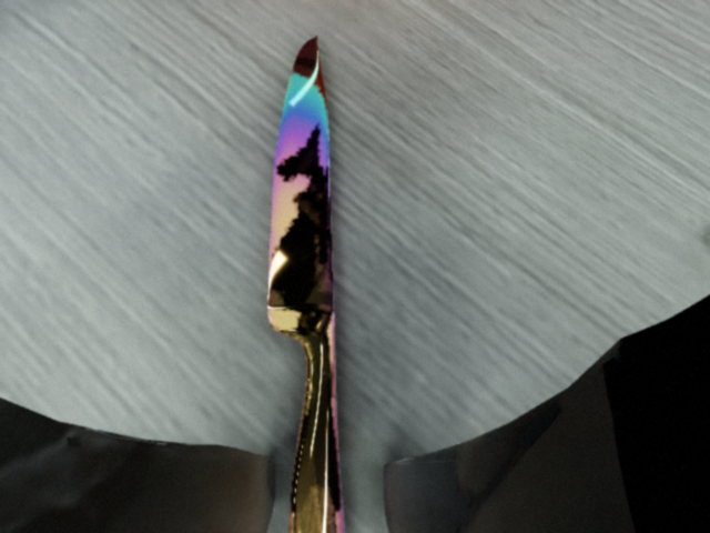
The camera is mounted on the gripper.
the depth at the iridescent knife located at (298, 166)?
[A] 20.1 centimetres
[B] 9.2 centimetres
Answer:
[B]
distance from camera to the point at (450, 438)?
[A] 7.8 centimetres
[B] 13.2 centimetres
Answer:
[A]
What depth would a depth sensor at the camera report for the point at (267, 282)?
[A] 8.6 centimetres
[B] 15.1 centimetres
Answer:
[A]
How far is the point at (271, 526) from where the picture was taken?
[A] 7.3 centimetres
[B] 0.9 centimetres
[C] 3.7 centimetres
[D] 1.9 centimetres
Answer:
[A]
What's the distance to the point at (21, 180) from the camera position?
[A] 2.5 centimetres
[B] 4.8 centimetres
[C] 9.2 centimetres
Answer:
[C]
What distance separates the point at (566, 163) from the camera?
[A] 14.2 centimetres
[B] 9.7 centimetres
Answer:
[B]
Along the viewing direction, how far away is the point at (409, 383)?
[A] 17.4 centimetres
[B] 8.1 centimetres
[C] 37.3 centimetres
Answer:
[B]
Less than 3.4 centimetres from the camera: is that where the point at (95, 317) is?
[A] Yes
[B] No
Answer:
[B]
